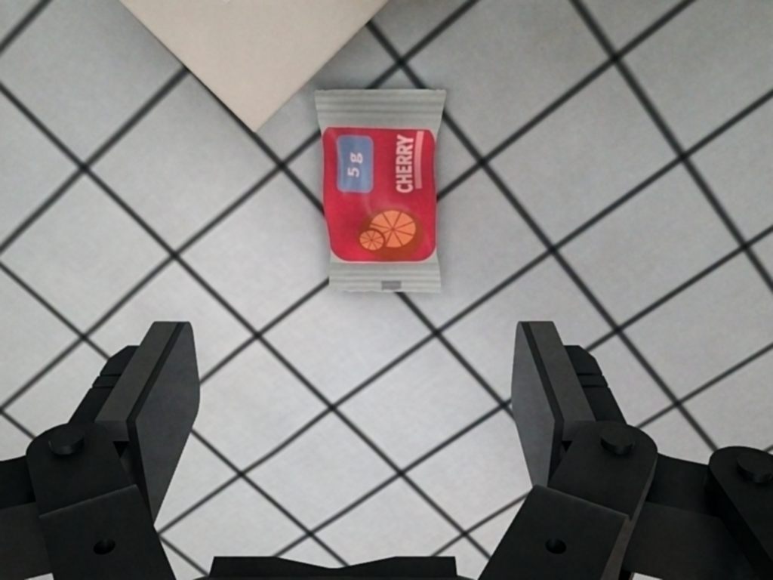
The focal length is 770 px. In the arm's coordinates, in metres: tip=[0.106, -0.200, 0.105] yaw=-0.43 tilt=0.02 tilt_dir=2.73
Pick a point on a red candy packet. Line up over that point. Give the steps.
Red candy packet: pixel (395, 144)
Where the gripper would land: (369, 223)
Error right in the image ≈ 0.007 m
Error up in the image ≈ 0.024 m
Image right, in the arm's axes = (cos(yaw), sin(yaw)) = (cos(-0.43), sin(-0.43)) = (0.909, -0.417)
Image up, in the arm's axes = (-sin(yaw), cos(yaw)) = (0.417, 0.909)
Move = error right * image right + error up * image up = 0.007 * (0.909, -0.417) + 0.024 * (0.417, 0.909) = (0.016, 0.019) m
New position = tip + move = (0.106, -0.200) + (0.016, 0.019) = (0.122, -0.181) m
Distance to move = sqrt(0.016^2 + 0.019^2) = 0.025 m
Lined up already (within 0.02 m)? 0.025 >= 0.02, so no
